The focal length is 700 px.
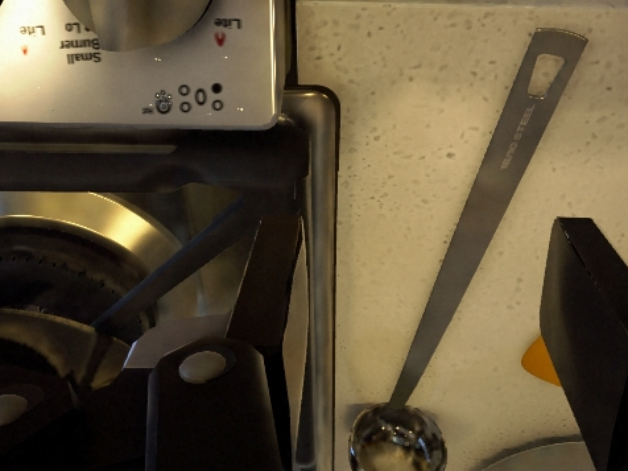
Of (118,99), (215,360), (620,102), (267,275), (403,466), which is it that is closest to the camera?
(215,360)

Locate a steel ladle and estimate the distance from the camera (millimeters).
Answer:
(502, 170), 307 millimeters

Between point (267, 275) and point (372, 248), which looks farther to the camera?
point (372, 248)

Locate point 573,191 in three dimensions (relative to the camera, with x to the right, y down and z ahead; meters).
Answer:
(0.119, -0.020, 0.317)

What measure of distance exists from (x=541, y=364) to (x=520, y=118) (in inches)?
6.77

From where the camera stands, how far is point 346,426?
453 mm

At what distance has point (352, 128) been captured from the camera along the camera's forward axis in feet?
0.98

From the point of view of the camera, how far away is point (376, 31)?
10.55 inches

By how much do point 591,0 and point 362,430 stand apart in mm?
282

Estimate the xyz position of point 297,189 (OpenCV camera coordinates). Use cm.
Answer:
(-0.6, -1.8, 26.9)

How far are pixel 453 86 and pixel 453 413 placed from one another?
0.24 m

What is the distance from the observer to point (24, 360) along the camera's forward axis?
0.29 meters

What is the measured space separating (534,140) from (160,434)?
0.26 m

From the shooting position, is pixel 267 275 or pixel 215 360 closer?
pixel 215 360

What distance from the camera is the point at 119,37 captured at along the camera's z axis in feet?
0.72

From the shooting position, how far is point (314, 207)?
0.32 meters

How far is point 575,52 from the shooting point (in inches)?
10.57

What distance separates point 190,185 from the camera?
357mm
